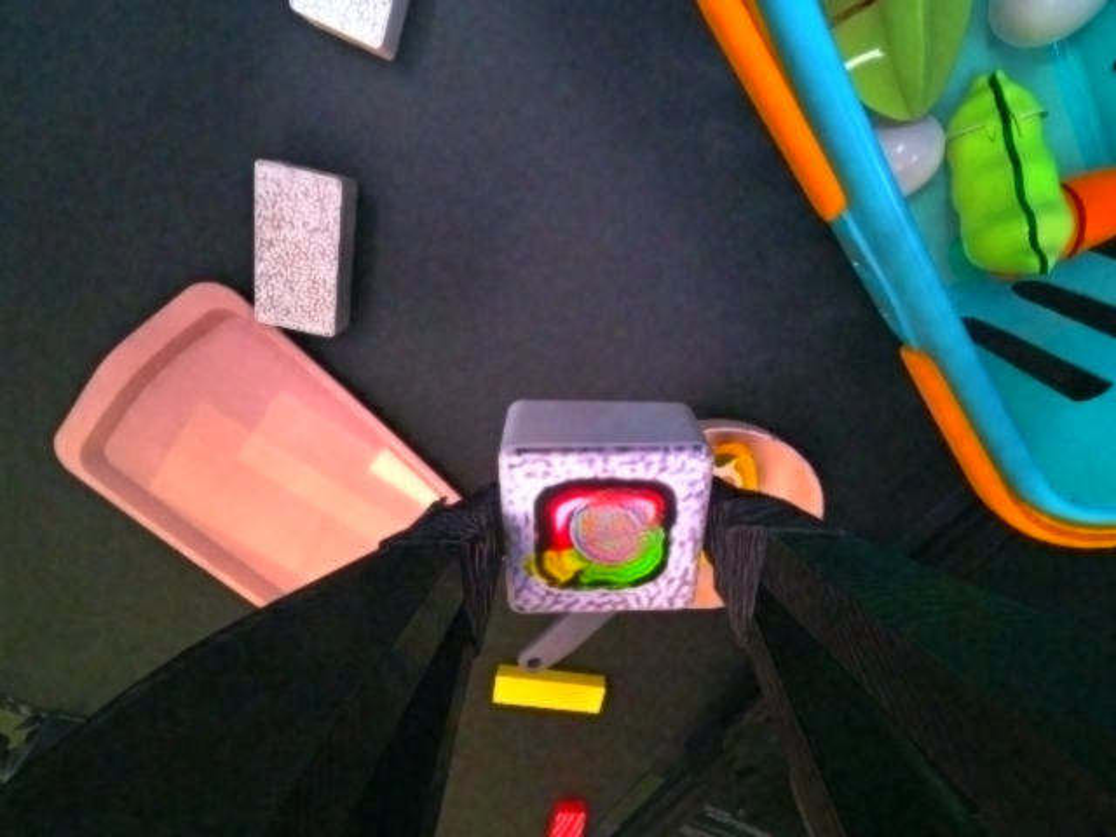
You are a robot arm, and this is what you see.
Edge to edge, how wide is the white sushi slice located at (578, 520)? Measure in centimeters. Return JSON.

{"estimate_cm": 3.7}

Tell me the distance between the white sushi slice located at (578, 520) and the green long toy vegetable located at (982, 215). Measure in centimeters. Return JSON.

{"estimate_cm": 23.0}

